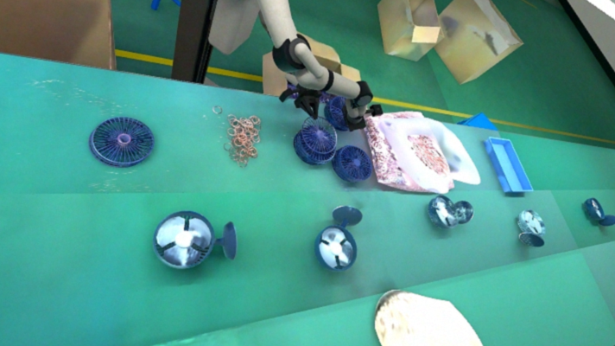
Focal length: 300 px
From this vantage point, how far off is the round grille at [128, 137]? No need to be exact.
33 inches
How far off is the blue tray at [507, 168] from whoever took this picture? No need to be exact.
69 inches
the blue round fixture at [182, 254] or the dark blue spoked disc at [317, 130] nearer to camera
the blue round fixture
Estimate the distance from the camera to the spot at pixel [321, 112]. No need to be exact.
49 inches
What distance is the spot at pixel [104, 343] from the camera at? No need to be exact.
26 inches
distance from camera to the spot at pixel [211, 109]? No need to be exact.
40 inches
please estimate depth for the spot at pixel [87, 92]
No need to be exact.
34 inches
From the blue round fixture at [182, 254], how far is the round grille at [128, 137]? No need to be exact.
14 inches
